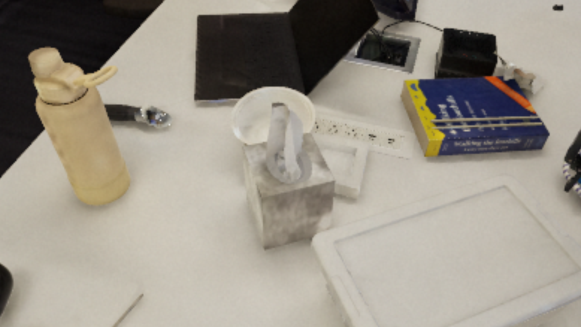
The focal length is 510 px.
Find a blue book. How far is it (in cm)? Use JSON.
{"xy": [490, 91], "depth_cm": 104.4}
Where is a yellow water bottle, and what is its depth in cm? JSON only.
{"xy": [109, 175], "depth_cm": 82.3}
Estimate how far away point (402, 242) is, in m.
0.671
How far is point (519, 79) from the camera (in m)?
1.079
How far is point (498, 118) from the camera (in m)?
0.978
